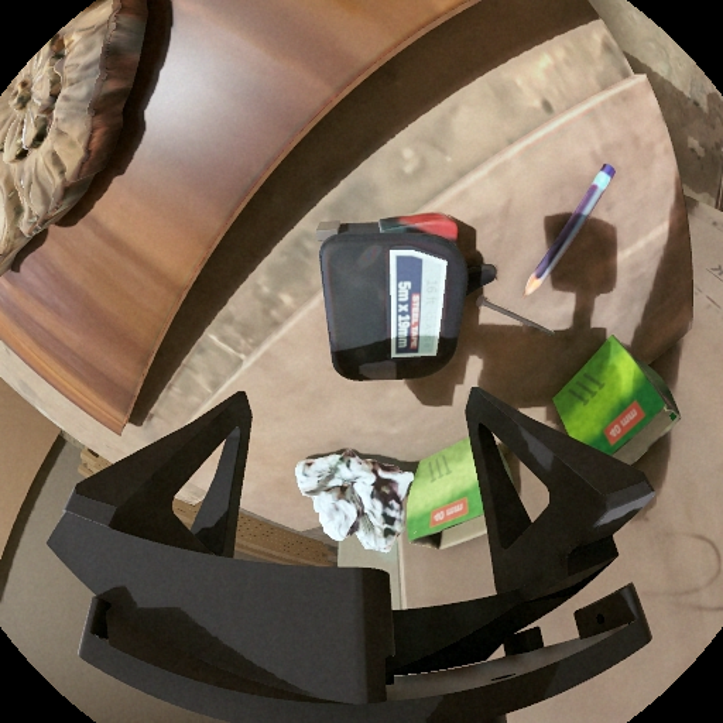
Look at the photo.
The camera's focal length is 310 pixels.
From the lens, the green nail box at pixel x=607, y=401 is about 172 mm away.
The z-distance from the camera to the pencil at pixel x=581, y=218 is 125 mm.
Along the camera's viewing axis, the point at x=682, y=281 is 147 mm out.
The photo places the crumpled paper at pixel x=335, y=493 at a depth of 249 mm.
